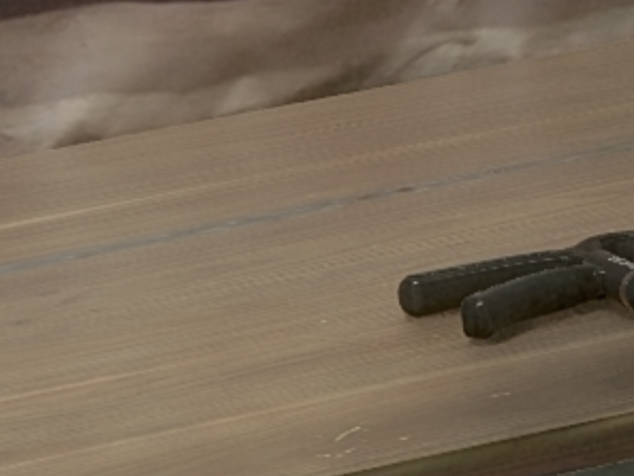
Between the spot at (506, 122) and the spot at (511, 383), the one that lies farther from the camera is the spot at (506, 122).
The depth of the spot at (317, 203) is 2.23 m.
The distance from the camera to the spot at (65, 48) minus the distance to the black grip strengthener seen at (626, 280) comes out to 0.51 m.
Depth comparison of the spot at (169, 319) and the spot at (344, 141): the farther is the spot at (344, 141).
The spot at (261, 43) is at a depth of 2.48 m.
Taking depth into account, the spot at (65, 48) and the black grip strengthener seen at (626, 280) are 0.62 m apart.
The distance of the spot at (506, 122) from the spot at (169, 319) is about 0.42 m.
